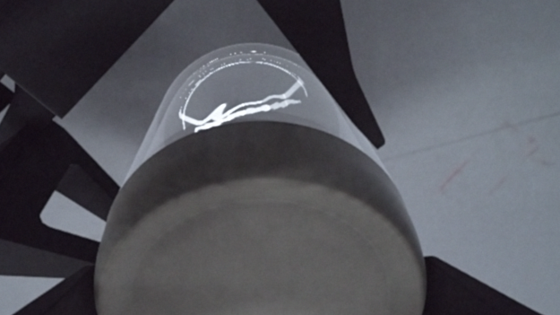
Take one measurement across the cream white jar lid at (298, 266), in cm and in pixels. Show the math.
Real size ≈ 7.3 cm
Edge pixels: (95, 266), (425, 266)
Size in the image = 425 − 95 = 330 px
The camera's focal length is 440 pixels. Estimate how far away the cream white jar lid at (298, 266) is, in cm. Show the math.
Depth = focal length × real size ÷ size in the image = 440 × 7.3 ÷ 330 = 9.7 cm
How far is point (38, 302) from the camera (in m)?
0.089
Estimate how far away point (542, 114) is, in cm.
19.6
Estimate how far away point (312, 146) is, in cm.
9.4
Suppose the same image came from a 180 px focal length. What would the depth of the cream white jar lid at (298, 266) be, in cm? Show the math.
Depth = focal length × real size ÷ size in the image = 180 × 7.3 ÷ 330 = 4.0 cm
